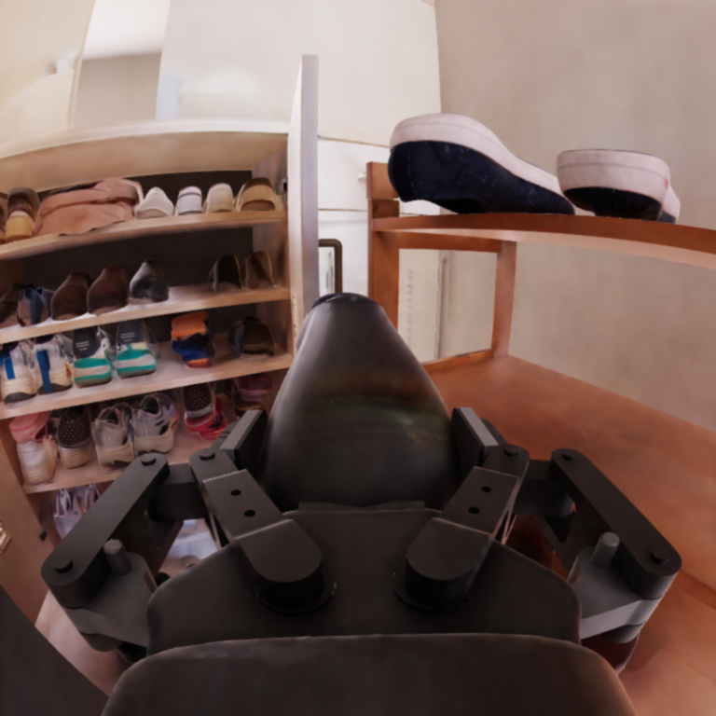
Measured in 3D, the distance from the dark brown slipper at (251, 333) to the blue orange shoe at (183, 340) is 14.8 centimeters.
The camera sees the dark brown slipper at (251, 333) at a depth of 76.5 centimeters.
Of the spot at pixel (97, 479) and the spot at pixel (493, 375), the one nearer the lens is the spot at pixel (493, 375).
